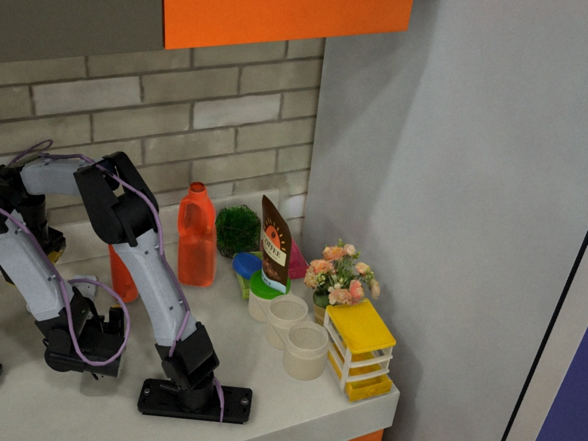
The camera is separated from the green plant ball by 5 feet.
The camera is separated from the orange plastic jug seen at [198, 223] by 5 feet.
